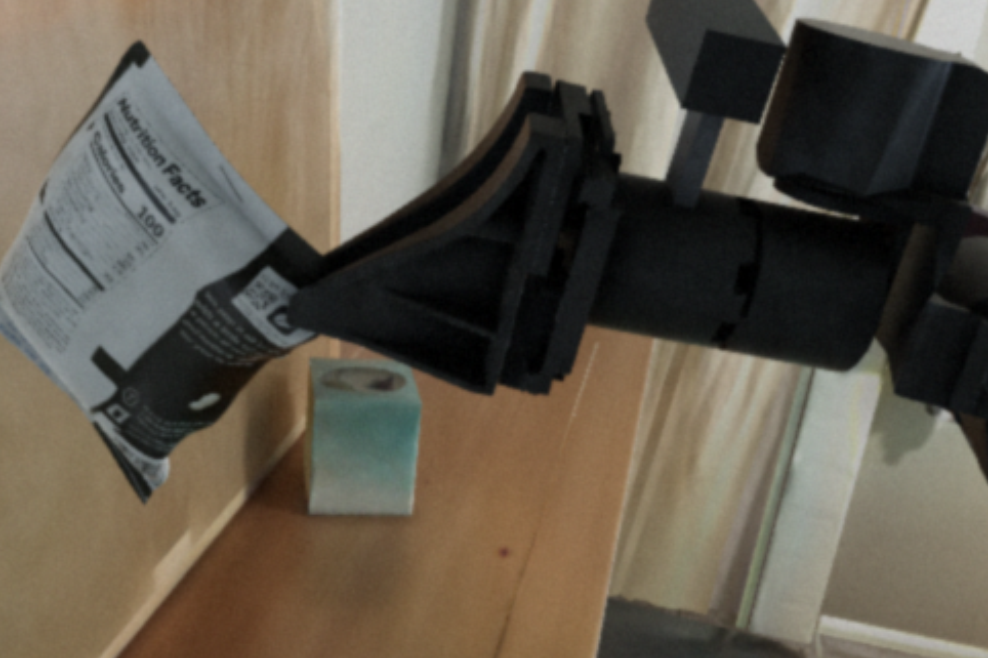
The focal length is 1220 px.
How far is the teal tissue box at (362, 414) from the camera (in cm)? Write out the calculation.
True size ≈ 16.9 cm
Edges: (359, 516), (365, 359)
Apparent size = √((365 - 359)² + (516 - 359)²) = 157 px
Depth = focal length · true size / apparent size = 1220 · 16.9 / 157 = 131.3 cm
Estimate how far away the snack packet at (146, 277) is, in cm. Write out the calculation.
True size ≈ 11.2 cm
Edges: (49, 166), (243, 387)
Apparent size = √((243 - 49)² + (387 - 166)²) = 294 px
Depth = focal length · true size / apparent size = 1220 · 11.2 / 294 = 46.5 cm
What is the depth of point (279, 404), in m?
1.346
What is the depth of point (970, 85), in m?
0.404
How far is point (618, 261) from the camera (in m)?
0.417
